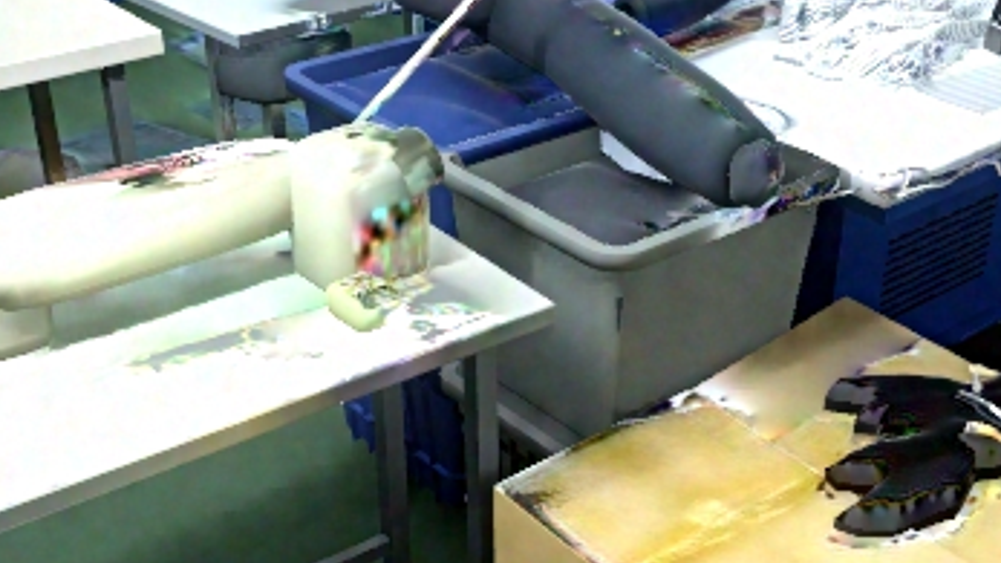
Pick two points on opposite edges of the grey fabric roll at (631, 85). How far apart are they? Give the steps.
Physical size ≈ 16.9 cm
Opposite edges: (602, 127), (663, 43)
Apparent size = √((663 - 602)² + (127 - 43)²) = 104 px
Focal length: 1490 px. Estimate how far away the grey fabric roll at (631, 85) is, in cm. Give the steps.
Distance from the camera = focal length × physical size / apparent size = 1490 × 16.9 / 104 = 242.1 cm
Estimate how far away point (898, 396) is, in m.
2.426
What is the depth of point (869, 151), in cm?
256.1
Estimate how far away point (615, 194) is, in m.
2.515
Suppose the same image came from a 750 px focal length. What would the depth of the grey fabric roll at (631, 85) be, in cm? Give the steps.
Distance from the camera = focal length × physical size / apparent size = 750 × 16.9 / 104 = 121.9 cm
